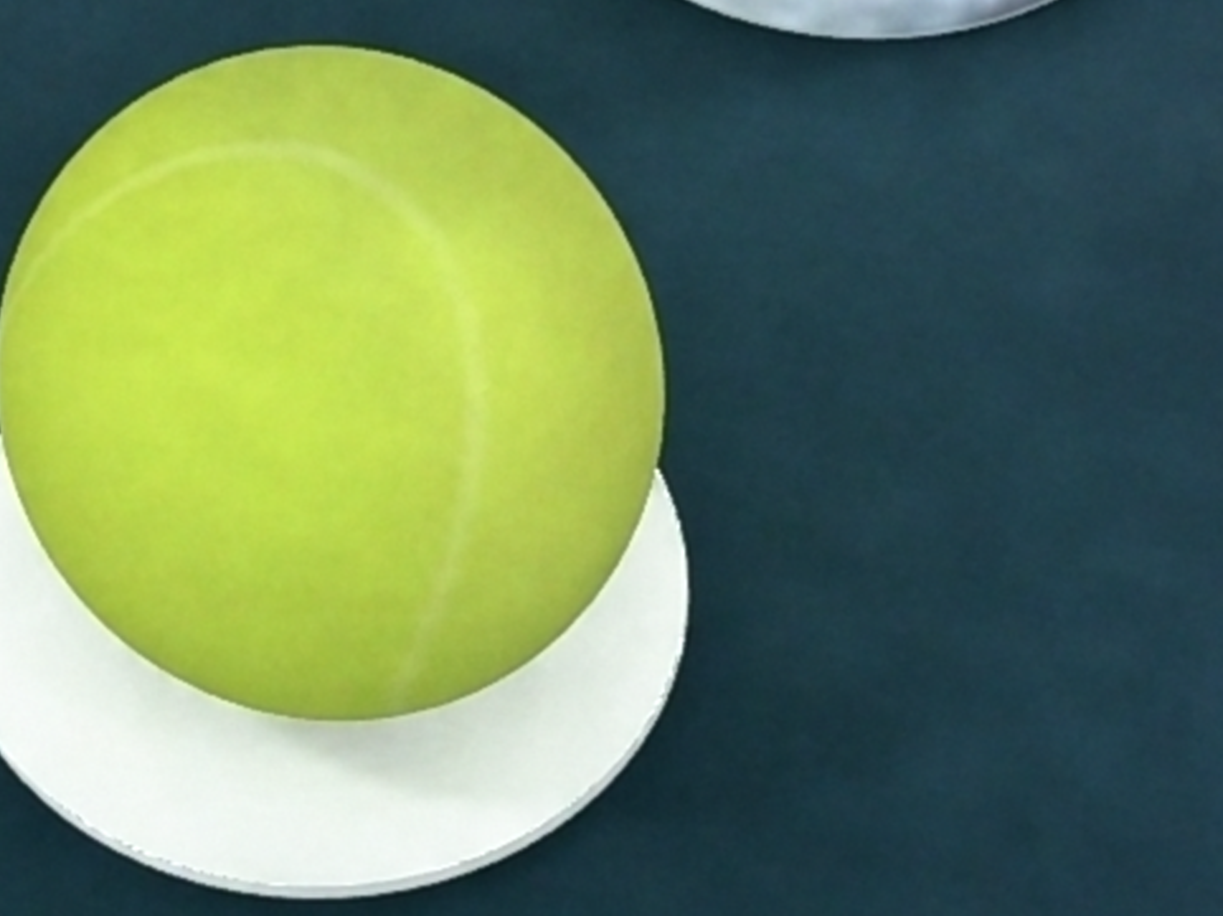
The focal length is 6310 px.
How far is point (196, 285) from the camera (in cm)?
56.1
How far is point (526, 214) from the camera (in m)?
0.569
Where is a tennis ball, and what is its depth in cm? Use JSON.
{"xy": [277, 386], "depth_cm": 55.7}
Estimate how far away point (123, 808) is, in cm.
59.8
